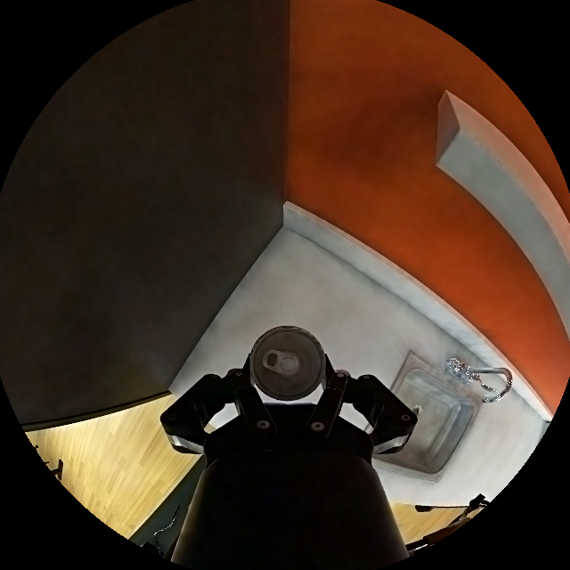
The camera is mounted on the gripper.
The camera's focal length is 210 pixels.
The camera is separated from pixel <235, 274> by 50.7 centimetres.
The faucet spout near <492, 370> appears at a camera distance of 32.7 centimetres.
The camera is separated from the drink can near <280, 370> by 13.3 centimetres.
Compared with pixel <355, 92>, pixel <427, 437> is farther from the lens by 32.1 centimetres.
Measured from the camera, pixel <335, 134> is 27.1 centimetres away.
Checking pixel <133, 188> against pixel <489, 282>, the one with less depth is pixel <133, 188>.
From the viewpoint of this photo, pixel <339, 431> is 8.2 centimetres away.
